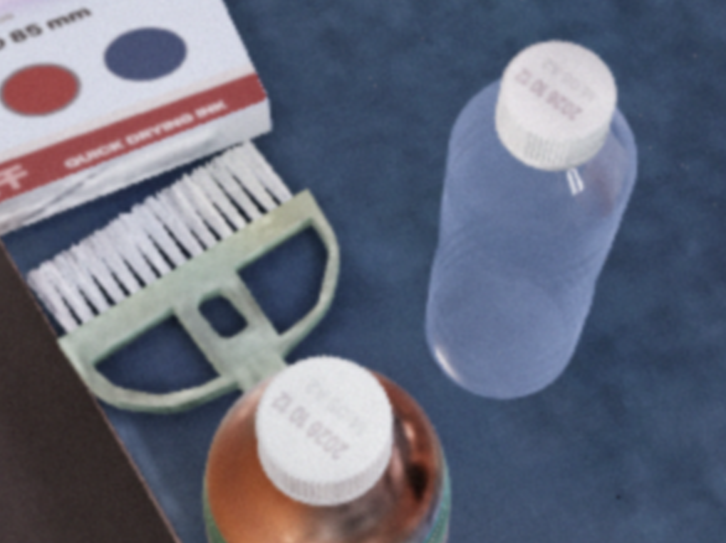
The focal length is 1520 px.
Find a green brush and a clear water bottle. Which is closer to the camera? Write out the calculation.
Green brush: pixel (187, 281), depth ≈ 56.5 cm
Clear water bottle: pixel (538, 276), depth ≈ 45.8 cm
Depths: 45.8 < 56.5
Closer: clear water bottle
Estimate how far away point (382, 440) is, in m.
0.340
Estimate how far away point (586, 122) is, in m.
0.408
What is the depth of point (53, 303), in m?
0.561
